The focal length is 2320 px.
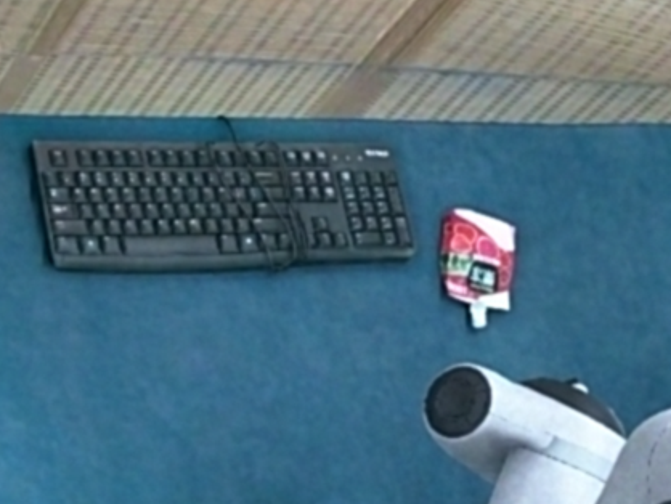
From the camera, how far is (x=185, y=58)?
3.13 m

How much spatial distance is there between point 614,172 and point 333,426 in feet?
1.84

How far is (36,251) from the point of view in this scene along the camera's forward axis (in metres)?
2.41

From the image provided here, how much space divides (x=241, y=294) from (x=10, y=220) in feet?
0.88

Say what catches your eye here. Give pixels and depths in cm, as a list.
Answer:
- black keyboard [267,227]: 253.0 cm

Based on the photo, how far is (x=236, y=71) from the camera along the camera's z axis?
10.456ft

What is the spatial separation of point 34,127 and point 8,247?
0.504 feet

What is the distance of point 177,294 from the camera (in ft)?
8.09

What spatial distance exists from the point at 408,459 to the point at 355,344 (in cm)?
13.9

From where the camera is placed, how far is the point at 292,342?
2.50 m

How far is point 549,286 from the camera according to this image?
269.9cm

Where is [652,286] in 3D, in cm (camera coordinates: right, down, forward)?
(37.5, 4.0, 276.9)

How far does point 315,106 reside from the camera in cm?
332.9

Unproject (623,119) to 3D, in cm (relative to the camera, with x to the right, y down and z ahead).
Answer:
(41.7, -19.2, 338.2)

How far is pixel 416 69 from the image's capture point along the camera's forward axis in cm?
324.6

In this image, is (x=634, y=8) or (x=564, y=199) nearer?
(x=564, y=199)

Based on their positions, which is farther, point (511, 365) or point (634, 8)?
point (634, 8)
